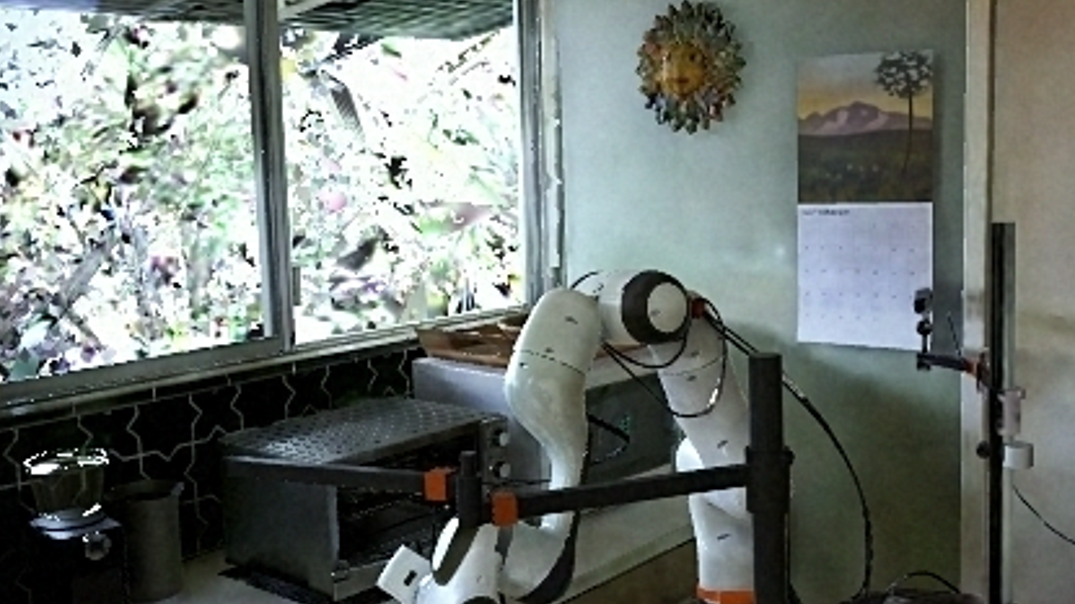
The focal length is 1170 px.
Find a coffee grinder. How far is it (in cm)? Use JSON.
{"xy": [71, 556], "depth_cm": 180.2}
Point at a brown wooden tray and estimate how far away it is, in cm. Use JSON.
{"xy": [472, 343], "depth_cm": 259.6}
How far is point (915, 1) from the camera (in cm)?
233.3
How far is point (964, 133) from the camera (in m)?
2.302
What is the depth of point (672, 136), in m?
2.742
